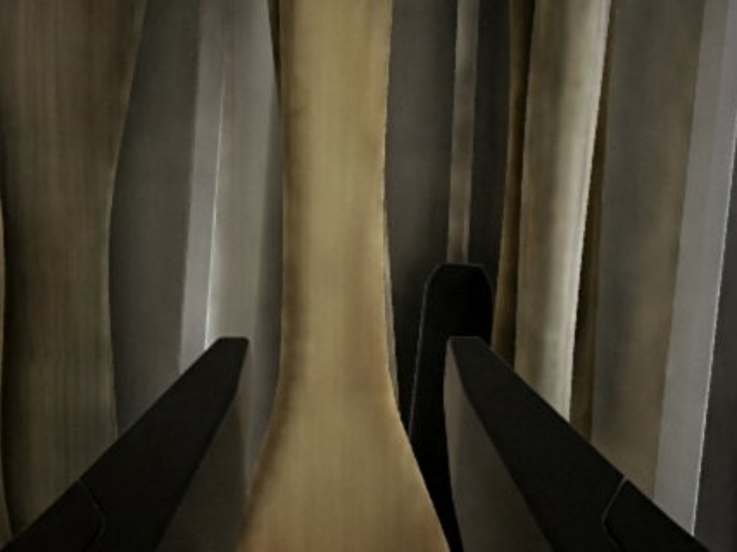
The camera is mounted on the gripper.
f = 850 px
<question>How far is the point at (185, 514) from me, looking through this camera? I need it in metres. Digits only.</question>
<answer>0.08</answer>
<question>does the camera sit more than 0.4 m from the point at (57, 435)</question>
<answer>no</answer>
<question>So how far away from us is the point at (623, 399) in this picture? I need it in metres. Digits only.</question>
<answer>0.17</answer>
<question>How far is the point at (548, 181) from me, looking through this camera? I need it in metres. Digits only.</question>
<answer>0.15</answer>
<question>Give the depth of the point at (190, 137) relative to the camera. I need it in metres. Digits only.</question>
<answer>0.19</answer>
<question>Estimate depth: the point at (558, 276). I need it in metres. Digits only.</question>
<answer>0.15</answer>
